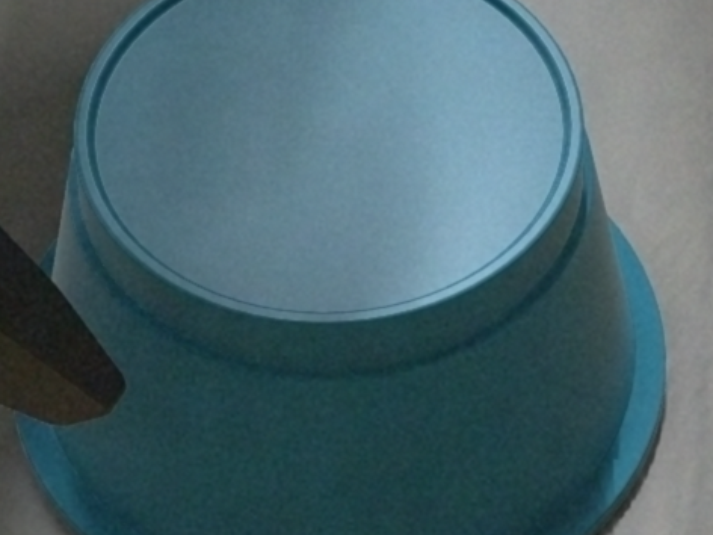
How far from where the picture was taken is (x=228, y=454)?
0.39 metres

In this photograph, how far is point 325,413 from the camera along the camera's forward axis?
1.248 ft

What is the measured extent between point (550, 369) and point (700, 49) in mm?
76

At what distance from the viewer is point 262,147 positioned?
0.39 metres

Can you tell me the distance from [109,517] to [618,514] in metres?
0.06

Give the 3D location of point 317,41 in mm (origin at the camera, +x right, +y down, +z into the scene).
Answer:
(-4, -25, 398)

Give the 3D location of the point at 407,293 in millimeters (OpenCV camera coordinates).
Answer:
(5, 3, 375)

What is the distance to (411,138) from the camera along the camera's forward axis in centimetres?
38.9

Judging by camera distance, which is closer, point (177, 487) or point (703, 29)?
point (177, 487)

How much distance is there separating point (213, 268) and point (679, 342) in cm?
7.0

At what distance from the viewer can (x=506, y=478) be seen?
0.39m

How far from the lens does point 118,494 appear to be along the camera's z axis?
402 mm

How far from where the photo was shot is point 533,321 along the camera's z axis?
15.13 inches

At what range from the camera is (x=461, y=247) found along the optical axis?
379mm

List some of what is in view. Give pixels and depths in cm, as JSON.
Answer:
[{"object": "small blue container", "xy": [328, 466], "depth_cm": 38.5}]
